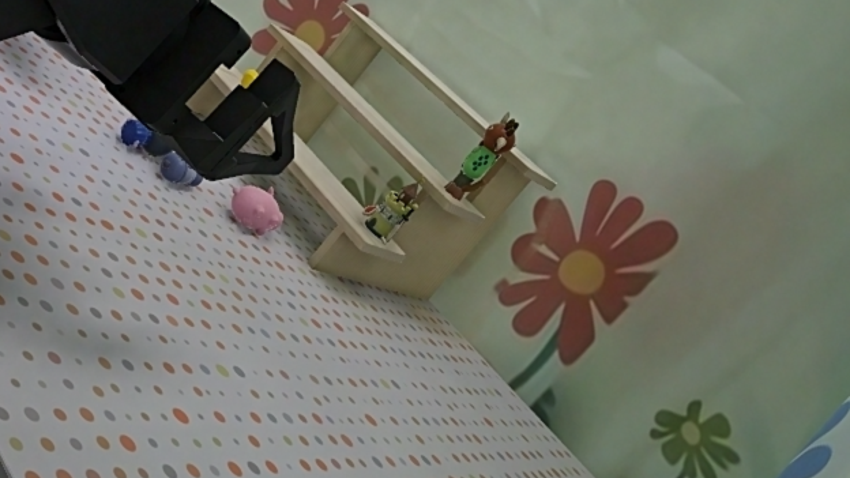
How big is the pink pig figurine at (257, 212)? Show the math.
Physical span ≈ 4.1 cm
Edges: (248, 186), (264, 232)
Span in pixels = sqrt((264 - 248)^2 + (232 - 186)^2) = 49 px
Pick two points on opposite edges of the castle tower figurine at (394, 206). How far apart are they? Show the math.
Physical span ≈ 6.3 cm
Edges: (370, 231), (423, 178)
Span in pixels = sqrt((423 - 370)^2 + (231 - 178)^2) = 75 px
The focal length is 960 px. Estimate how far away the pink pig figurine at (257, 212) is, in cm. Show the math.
Depth = focal length * physical span / span in pixels = 960 * 4.1 / 49 = 80.3 cm
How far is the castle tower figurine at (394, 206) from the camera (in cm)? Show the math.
Depth = focal length * physical span / span in pixels = 960 * 6.3 / 75 = 80.6 cm
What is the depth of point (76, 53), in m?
0.437
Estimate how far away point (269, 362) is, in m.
0.595
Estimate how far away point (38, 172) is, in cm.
60.3
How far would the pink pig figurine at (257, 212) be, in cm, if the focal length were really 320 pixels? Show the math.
Depth = focal length * physical span / span in pixels = 320 * 4.1 / 49 = 26.8 cm
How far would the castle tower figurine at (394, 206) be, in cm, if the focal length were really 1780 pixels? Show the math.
Depth = focal length * physical span / span in pixels = 1780 * 6.3 / 75 = 149.5 cm
